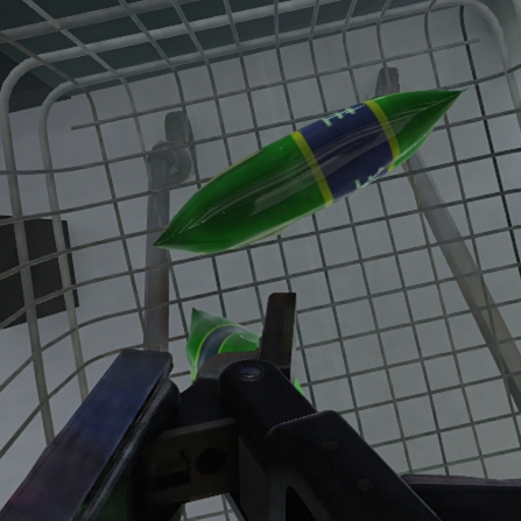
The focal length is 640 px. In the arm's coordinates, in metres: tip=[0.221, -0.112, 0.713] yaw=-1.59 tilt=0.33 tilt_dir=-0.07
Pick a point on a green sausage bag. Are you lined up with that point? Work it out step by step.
Green sausage bag: at (252, 197)
Going straight down, the gripper lands at: (326, 255)
Error right in the image ≈ -0.058 m
Error up in the image ≈ 0.041 m
Image right, in the arm's axes = (cos(yaw), sin(yaw)) = (cos(-1.59), sin(-1.59)) = (-0.019, -1.000)
Image up, in the arm's axes = (-sin(yaw), cos(yaw)) = (1.000, -0.019)
Move = error right × image right + error up × image up = -0.058 × (-0.019, -1.000) + 0.041 × (1.000, -0.019) = (0.042, 0.057) m
Target = tip + move = (0.221, -0.112) + (0.042, 0.057) = (0.263, -0.055) m
Distance to move = √(0.042² + 0.057²) = 0.071 m
Lined up (within 0.02 m)? 0.071 ≥ 0.02, so no
